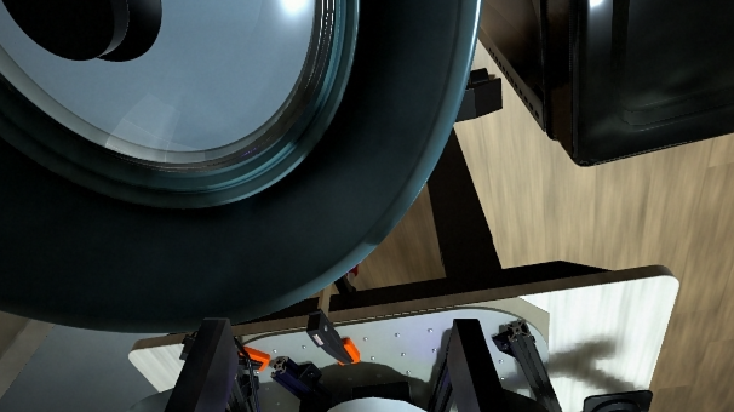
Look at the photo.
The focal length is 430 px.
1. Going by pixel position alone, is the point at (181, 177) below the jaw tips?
No.
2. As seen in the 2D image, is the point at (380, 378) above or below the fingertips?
The point at (380, 378) appears below the fingertips in the 2D image.
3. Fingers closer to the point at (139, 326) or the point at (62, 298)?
The point at (139, 326) — that one's closer.
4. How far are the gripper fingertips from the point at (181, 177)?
I'd put it at 6.4 in.
